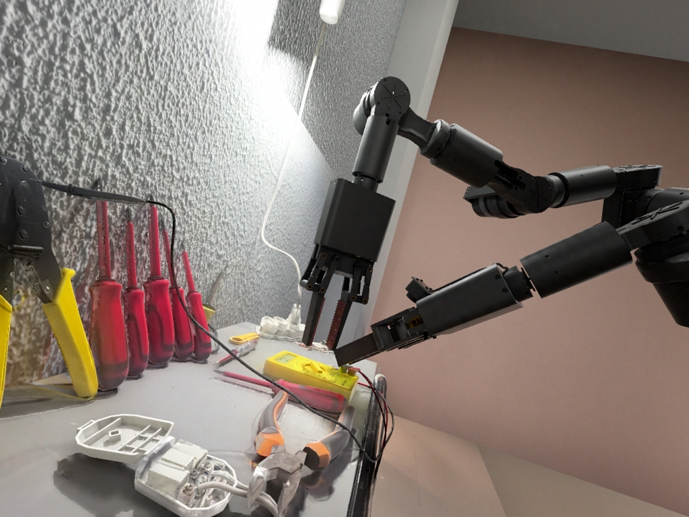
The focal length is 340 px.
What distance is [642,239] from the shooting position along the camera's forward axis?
1.000ft

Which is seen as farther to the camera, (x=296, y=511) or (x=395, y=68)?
(x=395, y=68)

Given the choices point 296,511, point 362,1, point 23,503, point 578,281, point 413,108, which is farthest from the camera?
point 413,108

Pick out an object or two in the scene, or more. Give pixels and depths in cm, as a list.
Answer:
- thin dark cable (236, 357): 31.4 cm
- white electrical housing (113, 437): 23.2 cm
- red screwdriver (133, 309): 37.0 cm

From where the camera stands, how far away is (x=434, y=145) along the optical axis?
20.97 inches

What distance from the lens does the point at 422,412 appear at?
218.4cm

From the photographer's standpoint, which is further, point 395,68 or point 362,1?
point 395,68

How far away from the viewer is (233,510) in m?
0.225

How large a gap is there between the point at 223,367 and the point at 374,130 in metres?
0.384

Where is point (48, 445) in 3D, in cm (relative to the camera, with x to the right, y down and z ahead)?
(-20.6, 13.0, 23.6)

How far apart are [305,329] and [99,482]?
0.287 meters

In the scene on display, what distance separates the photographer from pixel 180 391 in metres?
0.362

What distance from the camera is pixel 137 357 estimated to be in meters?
0.362

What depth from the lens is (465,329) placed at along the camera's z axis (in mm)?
2178

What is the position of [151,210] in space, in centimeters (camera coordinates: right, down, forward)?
(-23.5, -5.9, 41.5)

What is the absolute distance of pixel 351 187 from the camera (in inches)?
18.10

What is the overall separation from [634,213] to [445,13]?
1403 mm

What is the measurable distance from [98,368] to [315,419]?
0.725 feet
